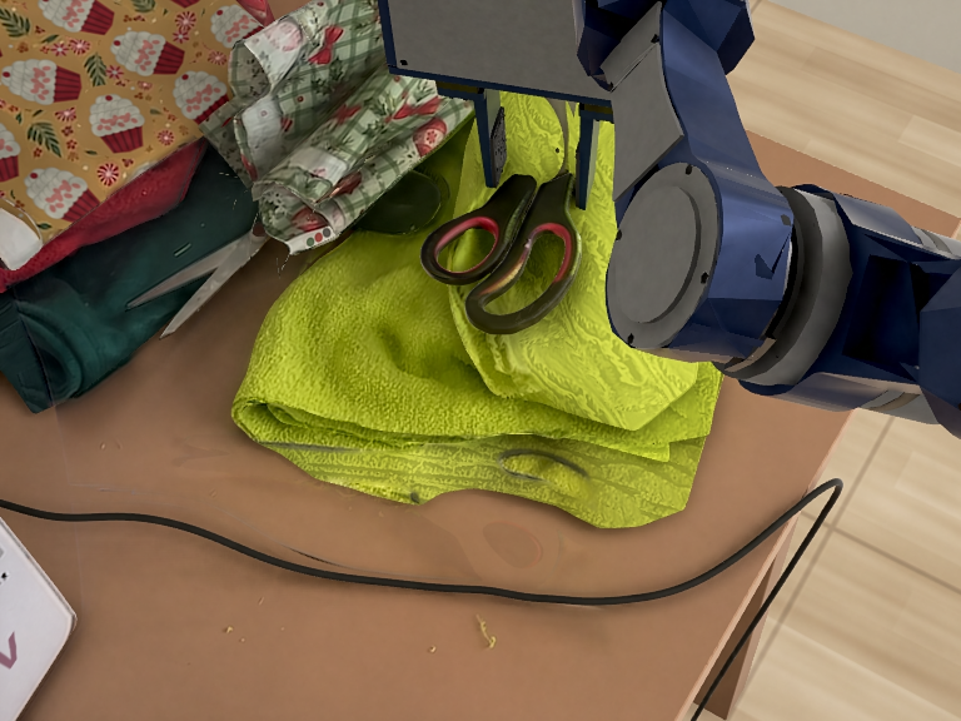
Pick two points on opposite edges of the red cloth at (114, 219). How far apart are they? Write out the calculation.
Actual size ≈ 12.8 cm
Edge pixels: (24, 280), (198, 164)
Size in pixels = √((198 - 24)² + (280 - 164)²) = 209 px
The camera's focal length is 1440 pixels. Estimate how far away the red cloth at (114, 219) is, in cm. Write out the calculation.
Depth = focal length × actual size / size in pixels = 1440 × 12.8 / 209 = 88.2 cm
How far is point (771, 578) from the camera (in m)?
1.236
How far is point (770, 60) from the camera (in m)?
2.040
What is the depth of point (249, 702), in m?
0.739
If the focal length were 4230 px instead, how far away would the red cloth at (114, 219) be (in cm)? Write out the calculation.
Depth = focal length × actual size / size in pixels = 4230 × 12.8 / 209 = 259.1 cm
